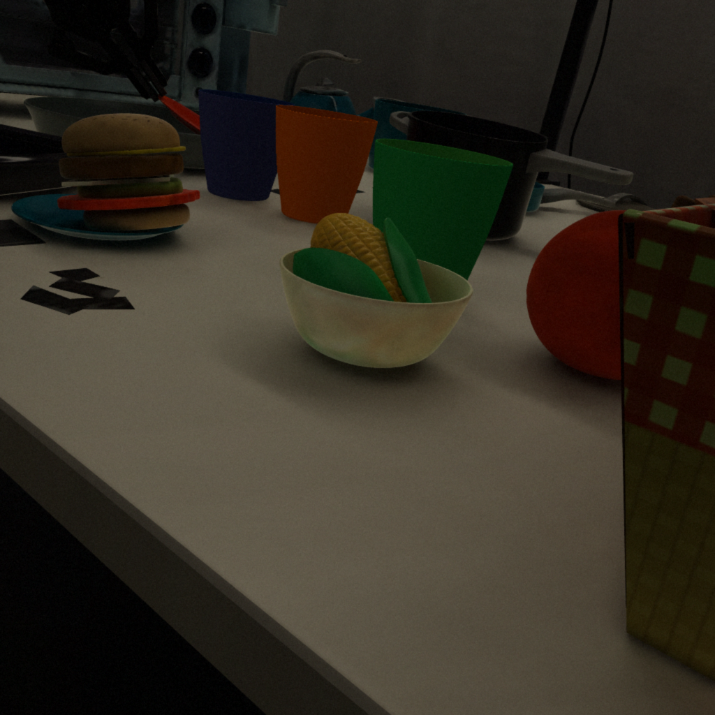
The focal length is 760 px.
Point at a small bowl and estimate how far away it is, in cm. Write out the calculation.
Location: (364, 324)
Edges: (287, 303), (458, 319)
Apparent size = √((458 - 287)² + (319 - 303)²) = 172 px
Actual size ≈ 7.0 cm
Distance from the camera = focal length × actual size / apparent size = 760 × 7.0 / 172 = 30.9 cm
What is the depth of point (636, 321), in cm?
15.4
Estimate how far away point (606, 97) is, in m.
1.44
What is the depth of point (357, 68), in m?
1.83
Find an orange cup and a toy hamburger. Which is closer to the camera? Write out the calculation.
Orange cup: pixel (306, 150), depth ≈ 54.7 cm
Toy hamburger: pixel (110, 196), depth ≈ 42.5 cm
Depths: 42.5 < 54.7
Closer to the camera: toy hamburger
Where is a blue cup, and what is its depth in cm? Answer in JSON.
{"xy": [242, 141], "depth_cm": 59.1}
